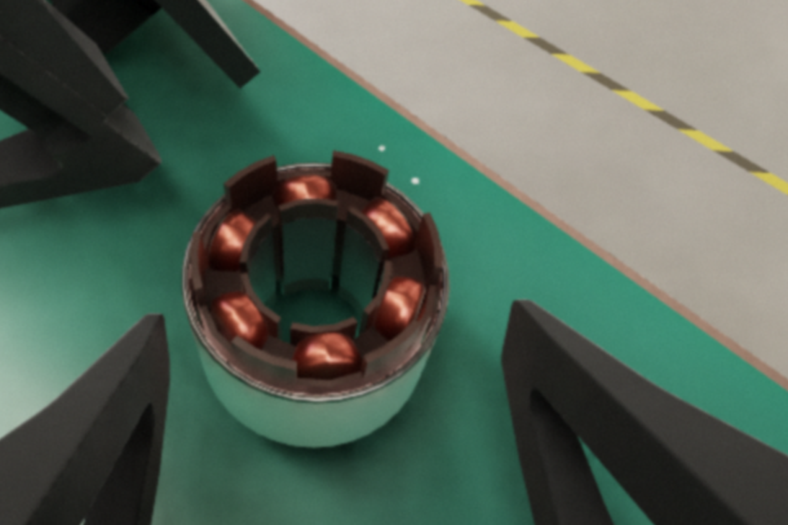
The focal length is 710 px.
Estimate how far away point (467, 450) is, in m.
0.137
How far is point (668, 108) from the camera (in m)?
1.152
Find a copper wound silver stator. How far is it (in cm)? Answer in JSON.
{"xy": [283, 232], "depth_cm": 12.9}
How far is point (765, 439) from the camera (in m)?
0.139
